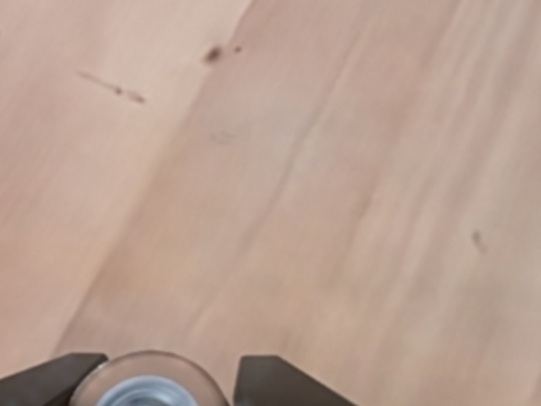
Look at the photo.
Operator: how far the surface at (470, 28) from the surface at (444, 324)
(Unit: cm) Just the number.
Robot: 7.5
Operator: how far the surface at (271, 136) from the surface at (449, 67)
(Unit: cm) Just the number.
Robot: 4.7
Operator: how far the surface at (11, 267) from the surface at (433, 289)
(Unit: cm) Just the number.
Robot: 9.1
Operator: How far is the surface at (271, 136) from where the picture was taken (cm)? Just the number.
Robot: 17.1
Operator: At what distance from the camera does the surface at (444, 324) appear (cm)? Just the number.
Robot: 15.5
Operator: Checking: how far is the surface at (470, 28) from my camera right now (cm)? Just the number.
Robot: 18.2
